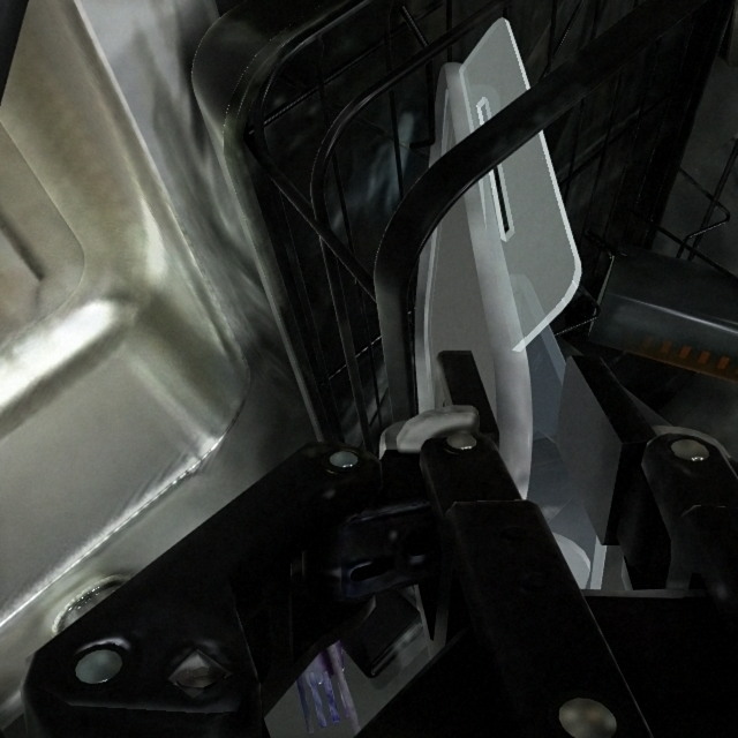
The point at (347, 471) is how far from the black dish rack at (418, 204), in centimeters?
8.2 cm
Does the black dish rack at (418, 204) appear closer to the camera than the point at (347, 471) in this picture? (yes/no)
no
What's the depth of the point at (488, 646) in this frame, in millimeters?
85 mm
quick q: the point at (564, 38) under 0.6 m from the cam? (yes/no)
yes
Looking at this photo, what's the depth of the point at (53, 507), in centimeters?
43.9 cm
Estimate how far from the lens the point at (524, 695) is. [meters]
0.076 m
